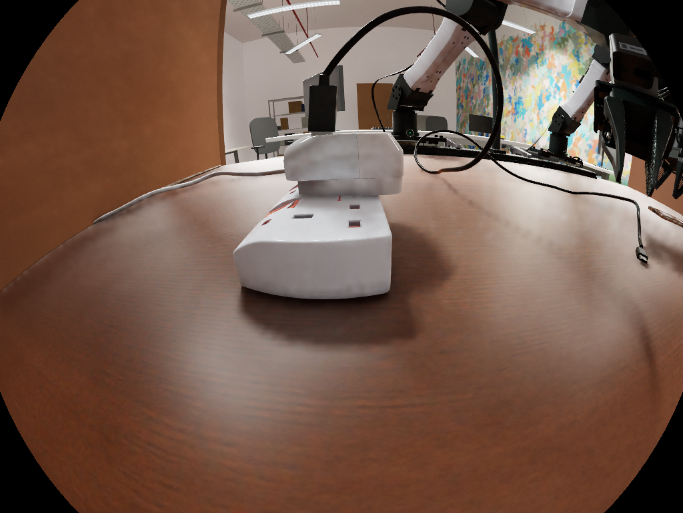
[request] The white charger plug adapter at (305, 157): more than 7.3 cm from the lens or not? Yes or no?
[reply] Yes
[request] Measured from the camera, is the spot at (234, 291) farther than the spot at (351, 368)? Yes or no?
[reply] Yes
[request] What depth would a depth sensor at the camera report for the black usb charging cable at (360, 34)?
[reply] Around 9.5 cm.
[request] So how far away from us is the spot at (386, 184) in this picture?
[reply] 12.8 cm or so.
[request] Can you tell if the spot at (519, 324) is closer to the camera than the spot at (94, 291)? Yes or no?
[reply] Yes
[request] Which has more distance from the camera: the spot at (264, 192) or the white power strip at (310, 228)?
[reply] The farther one is the spot at (264, 192).
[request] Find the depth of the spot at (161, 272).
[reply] I'd say 12.1 cm.
